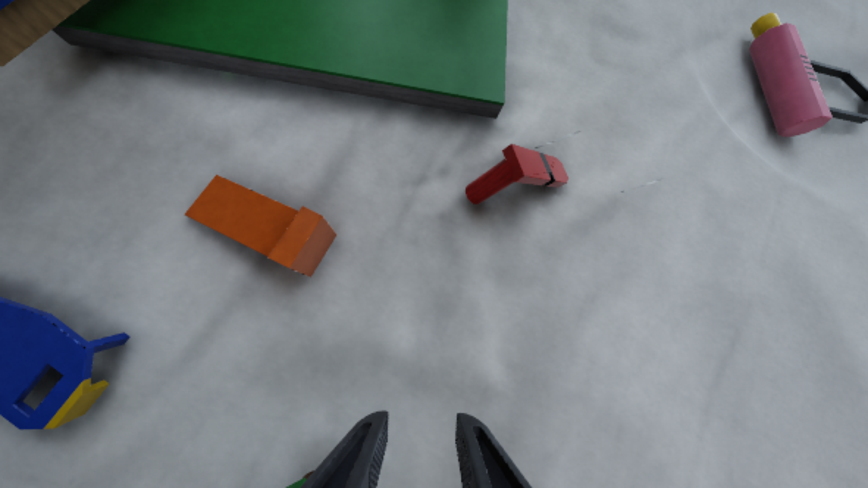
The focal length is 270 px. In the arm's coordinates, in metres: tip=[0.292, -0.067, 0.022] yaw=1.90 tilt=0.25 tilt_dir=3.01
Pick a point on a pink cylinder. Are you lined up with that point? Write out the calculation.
Pink cylinder: at (783, 81)
Going straight down, the gripper lands at: (412, 386)
Offset right in the picture ~ 0.263 m
Offset up in the picture ~ 0.210 m
Picture right, in the arm's axes = (cos(yaw), sin(yaw)) = (cos(1.90), sin(1.90)) = (-0.323, 0.946)
Picture up, in the arm's axes = (-sin(yaw), cos(yaw)) = (-0.946, -0.323)
Move = offset right * picture right + offset up * picture up = 0.263 * (-0.323, 0.946) + 0.210 * (-0.946, -0.323) = (-0.284, 0.181) m
Goal = tip + move = (0.292, -0.067) + (-0.284, 0.181) = (0.008, 0.114) m
Length of the move = sqrt((-0.284)**2 + 0.181**2) = 0.337 m
Lined up (within 0.02 m)? 0.337 >= 0.02, so no
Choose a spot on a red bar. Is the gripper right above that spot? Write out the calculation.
Red bar: at (514, 160)
Going straight down, the gripper lands at: (412, 386)
Offset right in the picture ~ 0.042 m
Offset up in the picture ~ 0.108 m
Picture right, in the arm's axes = (cos(yaw), sin(yaw)) = (cos(1.90), sin(1.90)) = (-0.323, 0.946)
Picture up, in the arm's axes = (-sin(yaw), cos(yaw)) = (-0.946, -0.323)
Move = offset right * picture right + offset up * picture up = 0.042 * (-0.323, 0.946) + 0.108 * (-0.946, -0.323) = (-0.116, 0.005) m
Goal = tip + move = (0.292, -0.067) + (-0.116, 0.005) = (0.176, -0.062) m
Length of the move = sqrt((-0.116)**2 + 0.005**2) = 0.116 m
Lined up (within 0.02 m)? 0.116 >= 0.02, so no
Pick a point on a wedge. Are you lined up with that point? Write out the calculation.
Wedge: at (295, 237)
Going straight down, the gripper lands at: (412, 386)
Offset right in the picture ~ -0.055 m
Offset up in the picture ~ 0.065 m
Picture right, in the arm's axes = (cos(yaw), sin(yaw)) = (cos(1.90), sin(1.90)) = (-0.323, 0.946)
Picture up, in the arm's axes = (-sin(yaw), cos(yaw)) = (-0.946, -0.323)
Move = offset right * picture right + offset up * picture up = -0.055 * (-0.323, 0.946) + 0.065 * (-0.946, -0.323) = (-0.044, -0.073) m
Goal = tip + move = (0.292, -0.067) + (-0.044, -0.073) = (0.248, -0.140) m
Length of the move = sqrt((-0.044)**2 + (-0.073)**2) = 0.085 m
Lined up (within 0.02 m)? 0.085 >= 0.02, so no
